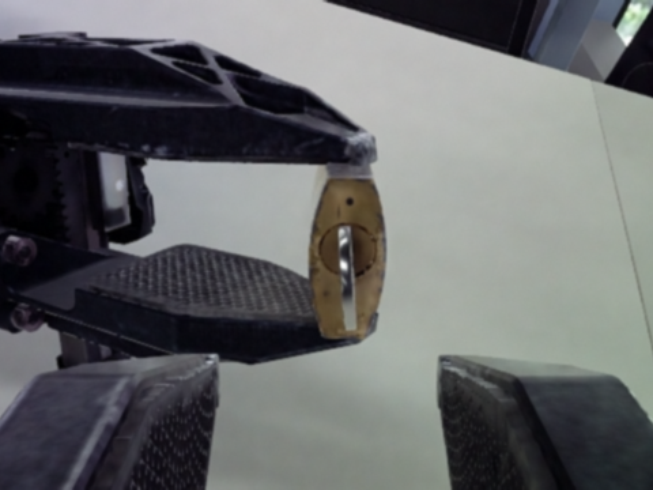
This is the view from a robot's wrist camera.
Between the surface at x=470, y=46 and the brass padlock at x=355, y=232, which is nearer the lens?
The brass padlock at x=355, y=232.
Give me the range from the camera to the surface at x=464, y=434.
Close to 7 centimeters.
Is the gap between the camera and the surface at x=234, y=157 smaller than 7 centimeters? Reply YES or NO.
NO
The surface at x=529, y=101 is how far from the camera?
Around 54 centimeters.
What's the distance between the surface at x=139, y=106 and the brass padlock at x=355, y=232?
4 centimeters
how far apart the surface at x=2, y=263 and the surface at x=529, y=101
My estimate is 45 centimeters.
